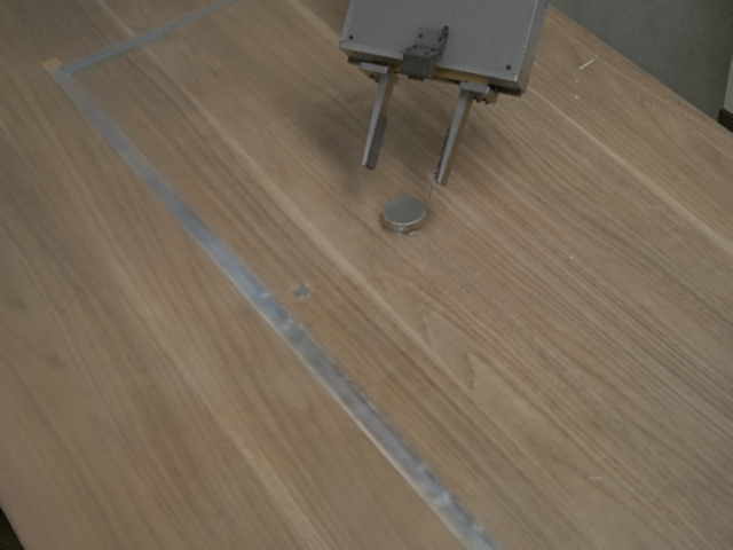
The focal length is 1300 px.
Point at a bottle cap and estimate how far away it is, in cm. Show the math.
Position in the image: (401, 215)
Edges: (383, 215), (425, 215)
Size in the image = 425 - 383 = 42 px
Actual size: about 3.7 cm
Depth = focal length * actual size / size in the image = 1300 * 3.7 / 42 = 114.5 cm
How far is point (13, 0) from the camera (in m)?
1.454
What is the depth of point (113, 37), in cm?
139.2
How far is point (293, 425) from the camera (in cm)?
100.4
